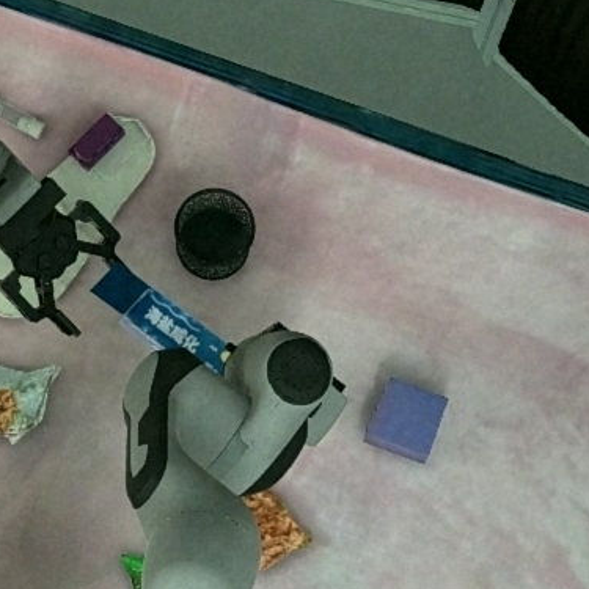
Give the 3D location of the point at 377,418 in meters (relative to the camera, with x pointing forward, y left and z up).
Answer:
(4.492, -0.093, -0.138)

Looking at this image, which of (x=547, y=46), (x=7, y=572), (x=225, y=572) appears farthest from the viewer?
(x=547, y=46)

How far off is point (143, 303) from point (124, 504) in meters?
0.276

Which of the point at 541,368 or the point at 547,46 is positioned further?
the point at 547,46

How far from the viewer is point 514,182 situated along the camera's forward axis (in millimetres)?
4619

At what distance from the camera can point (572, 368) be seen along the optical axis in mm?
4582

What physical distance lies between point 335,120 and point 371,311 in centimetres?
22.7

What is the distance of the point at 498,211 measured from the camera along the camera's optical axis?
4.611m

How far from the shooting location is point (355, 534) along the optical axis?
4.540 meters

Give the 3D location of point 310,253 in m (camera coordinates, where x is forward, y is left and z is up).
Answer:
(4.594, -0.018, 0.047)

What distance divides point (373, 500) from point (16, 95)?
2.030 feet

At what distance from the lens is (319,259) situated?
4593mm

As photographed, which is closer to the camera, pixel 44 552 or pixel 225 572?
pixel 225 572

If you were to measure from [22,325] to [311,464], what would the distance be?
363 mm

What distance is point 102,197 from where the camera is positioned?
15.059 ft

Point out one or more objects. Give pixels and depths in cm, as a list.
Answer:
- purple cube (396, 432): 449.0 cm
- black mesh pen holder (209, 236): 458.9 cm
- purple block (90, 143): 456.2 cm

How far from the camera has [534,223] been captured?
4.610 metres

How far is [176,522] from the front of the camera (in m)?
3.876
